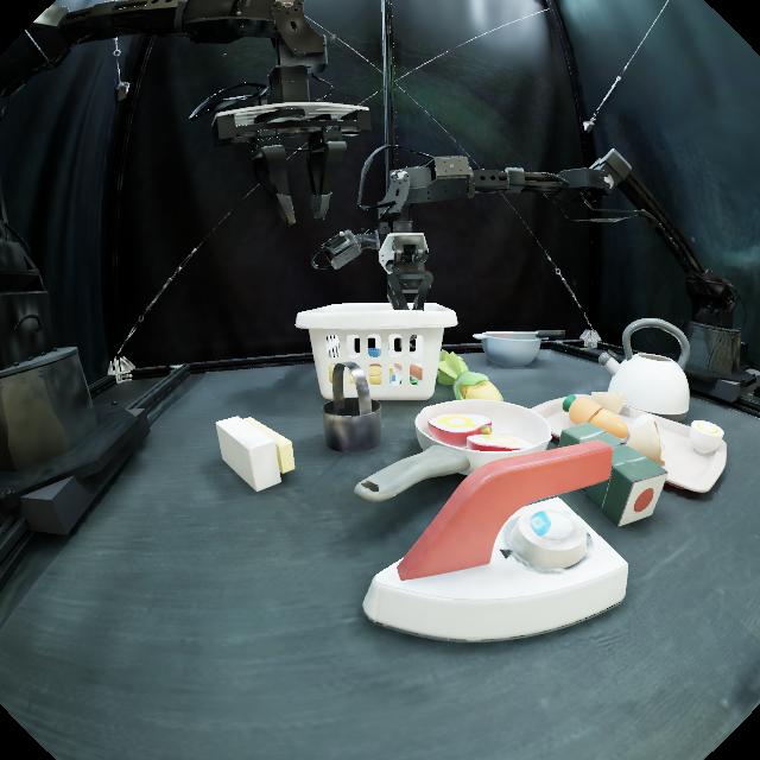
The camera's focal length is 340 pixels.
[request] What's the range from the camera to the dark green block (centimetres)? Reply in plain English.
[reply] Seen from the camera, the dark green block lies at a depth of 16.6 cm.
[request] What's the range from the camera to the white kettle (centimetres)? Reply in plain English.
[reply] Seen from the camera, the white kettle lies at a depth of 31.3 cm.
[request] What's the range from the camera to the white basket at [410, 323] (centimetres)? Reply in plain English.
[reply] Seen from the camera, the white basket at [410, 323] lies at a depth of 38.0 cm.
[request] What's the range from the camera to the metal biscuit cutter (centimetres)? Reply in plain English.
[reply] Seen from the camera, the metal biscuit cutter lies at a depth of 29.6 cm.
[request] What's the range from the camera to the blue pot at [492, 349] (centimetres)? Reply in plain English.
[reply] Seen from the camera, the blue pot at [492, 349] lies at a depth of 62.1 cm.
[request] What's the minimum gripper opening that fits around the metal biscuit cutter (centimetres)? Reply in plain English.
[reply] The metal biscuit cutter has a width of 5.6 cm.
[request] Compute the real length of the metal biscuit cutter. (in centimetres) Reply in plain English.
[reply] A ruler laid along the metal biscuit cutter would read about 7.9 cm.
